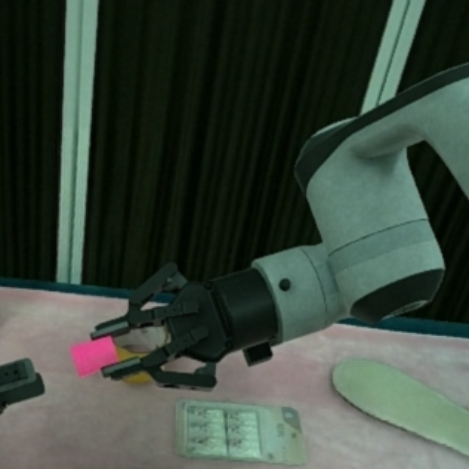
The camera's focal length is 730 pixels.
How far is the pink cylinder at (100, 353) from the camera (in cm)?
67.9
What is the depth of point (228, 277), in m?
0.717
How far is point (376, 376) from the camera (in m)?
1.102
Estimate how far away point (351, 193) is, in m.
0.632
